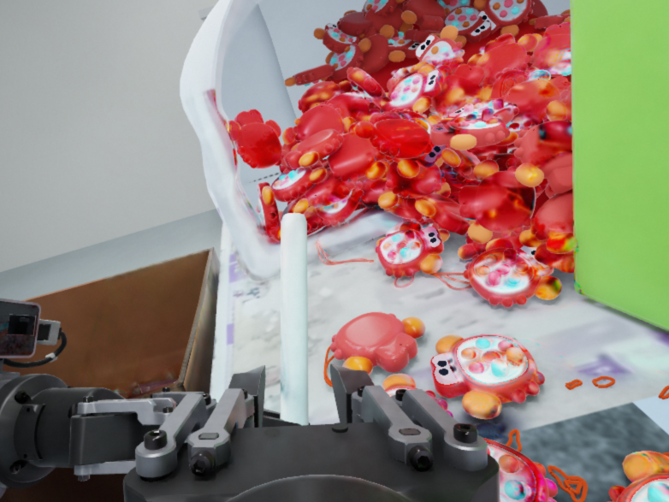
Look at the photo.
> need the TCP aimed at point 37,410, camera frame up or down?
down
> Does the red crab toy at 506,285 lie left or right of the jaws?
right
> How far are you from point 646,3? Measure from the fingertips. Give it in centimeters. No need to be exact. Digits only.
41
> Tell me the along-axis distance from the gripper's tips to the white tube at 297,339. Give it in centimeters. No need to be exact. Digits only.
2
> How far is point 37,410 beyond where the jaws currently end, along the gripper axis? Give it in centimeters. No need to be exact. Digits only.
5
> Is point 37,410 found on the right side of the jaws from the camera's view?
nope
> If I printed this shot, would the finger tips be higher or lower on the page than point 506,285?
lower
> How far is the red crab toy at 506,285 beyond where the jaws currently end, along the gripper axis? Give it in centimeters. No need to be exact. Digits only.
32
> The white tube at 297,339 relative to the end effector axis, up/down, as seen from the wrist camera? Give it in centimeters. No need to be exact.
up 1
